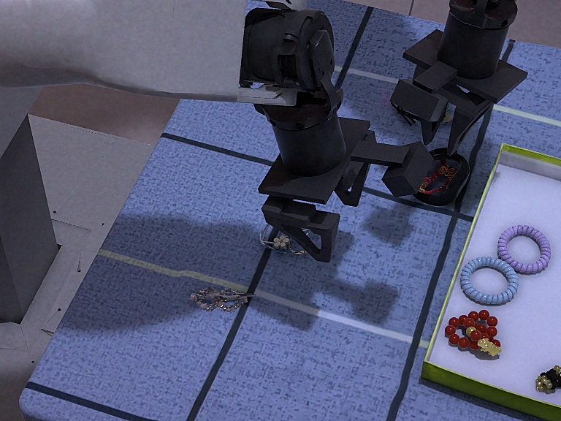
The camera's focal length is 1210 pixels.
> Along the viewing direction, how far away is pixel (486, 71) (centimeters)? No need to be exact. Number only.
113
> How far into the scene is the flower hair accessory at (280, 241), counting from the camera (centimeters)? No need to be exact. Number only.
120
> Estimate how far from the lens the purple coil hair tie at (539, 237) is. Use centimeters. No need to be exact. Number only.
121
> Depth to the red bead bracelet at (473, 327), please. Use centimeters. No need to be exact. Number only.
113
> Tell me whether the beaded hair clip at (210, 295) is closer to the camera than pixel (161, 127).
Yes.
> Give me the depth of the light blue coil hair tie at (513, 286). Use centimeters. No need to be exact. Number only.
117
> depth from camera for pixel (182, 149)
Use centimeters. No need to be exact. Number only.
129
